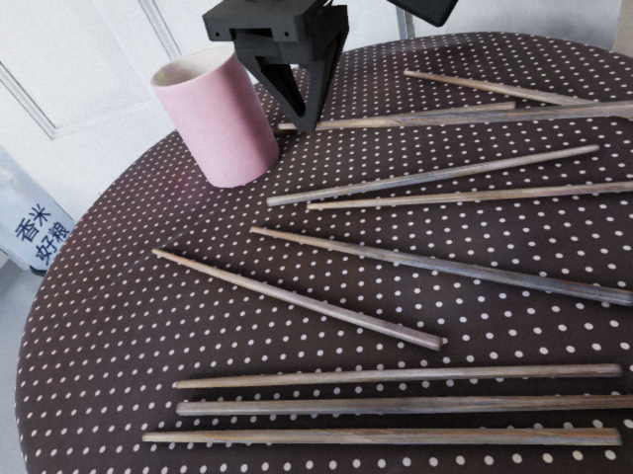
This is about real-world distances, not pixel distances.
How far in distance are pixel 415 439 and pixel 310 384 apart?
0.07 m

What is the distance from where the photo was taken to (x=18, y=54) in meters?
0.69

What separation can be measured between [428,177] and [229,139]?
17.8 cm

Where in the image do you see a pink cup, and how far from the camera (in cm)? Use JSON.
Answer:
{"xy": [218, 105], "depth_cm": 34.0}

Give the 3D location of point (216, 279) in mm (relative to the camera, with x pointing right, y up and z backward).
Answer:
(-78, -33, -311)

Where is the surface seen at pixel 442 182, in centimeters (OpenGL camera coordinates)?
(9.9, 4.3, -31.4)

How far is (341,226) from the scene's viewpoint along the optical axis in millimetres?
313

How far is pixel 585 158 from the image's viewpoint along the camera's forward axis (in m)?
0.29

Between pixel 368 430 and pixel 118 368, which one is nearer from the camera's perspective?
pixel 368 430

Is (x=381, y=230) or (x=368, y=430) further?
(x=381, y=230)

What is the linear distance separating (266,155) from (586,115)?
0.854 ft

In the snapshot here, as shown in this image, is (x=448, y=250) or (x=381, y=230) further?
(x=381, y=230)

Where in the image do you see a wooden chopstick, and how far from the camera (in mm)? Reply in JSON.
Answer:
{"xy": [479, 115], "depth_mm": 264}

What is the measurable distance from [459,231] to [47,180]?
924mm

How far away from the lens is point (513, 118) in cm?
25.7

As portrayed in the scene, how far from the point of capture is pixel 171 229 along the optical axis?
37.7 cm

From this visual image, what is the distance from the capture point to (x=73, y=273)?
0.37 m

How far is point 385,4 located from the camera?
608 mm

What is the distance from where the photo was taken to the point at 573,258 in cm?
23.6
